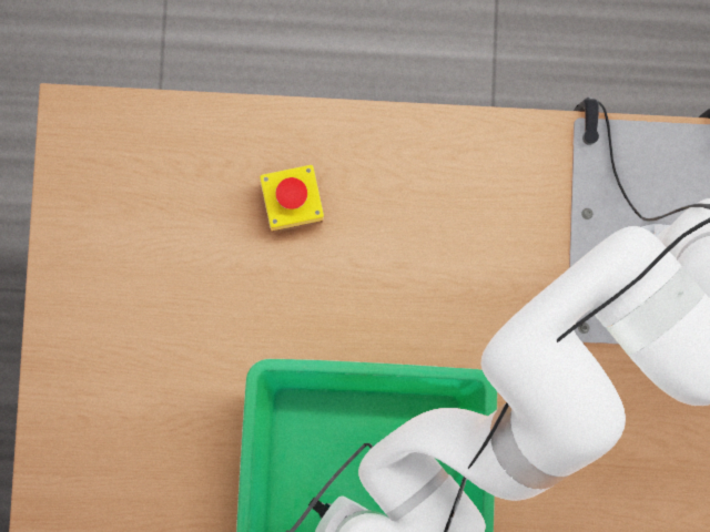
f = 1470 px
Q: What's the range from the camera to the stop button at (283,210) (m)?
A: I'd estimate 1.82 meters.
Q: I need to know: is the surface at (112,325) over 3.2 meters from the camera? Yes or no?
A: no
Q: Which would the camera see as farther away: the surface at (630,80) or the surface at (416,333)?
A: I think the surface at (630,80).
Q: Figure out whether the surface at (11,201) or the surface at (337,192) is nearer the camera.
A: Should be the surface at (337,192).
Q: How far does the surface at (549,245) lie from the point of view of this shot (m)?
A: The depth is 1.89 meters.
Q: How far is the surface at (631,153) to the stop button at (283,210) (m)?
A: 0.46 meters
